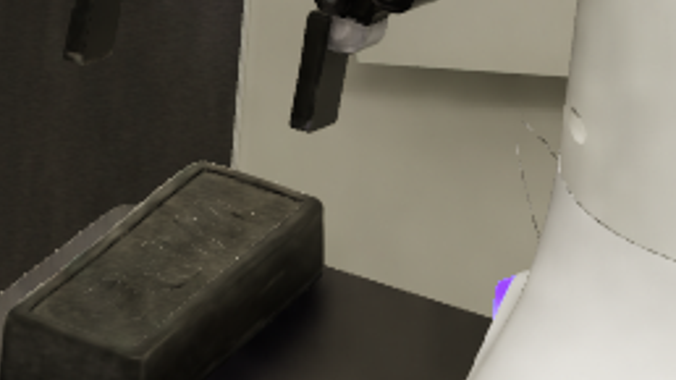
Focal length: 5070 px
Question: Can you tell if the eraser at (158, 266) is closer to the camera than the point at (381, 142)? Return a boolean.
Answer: True

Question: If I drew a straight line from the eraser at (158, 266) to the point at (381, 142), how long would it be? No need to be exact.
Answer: The segment joining the eraser at (158, 266) and the point at (381, 142) has a length of 0.5 meters.

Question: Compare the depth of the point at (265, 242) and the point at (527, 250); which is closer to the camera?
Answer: Between the point at (265, 242) and the point at (527, 250), the lens is nearest to the point at (265, 242).

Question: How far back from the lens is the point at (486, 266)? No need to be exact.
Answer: The camera sees the point at (486, 266) at a depth of 2.1 meters.

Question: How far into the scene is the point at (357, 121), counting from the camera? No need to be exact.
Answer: The estimated depth of the point at (357, 121) from the camera is 2.1 meters.

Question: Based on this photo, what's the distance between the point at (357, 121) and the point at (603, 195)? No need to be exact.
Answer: distance from the point at (357, 121) to the point at (603, 195) is roughly 0.8 meters

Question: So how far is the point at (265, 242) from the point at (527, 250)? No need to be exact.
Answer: The segment joining the point at (265, 242) and the point at (527, 250) has a length of 0.5 meters.

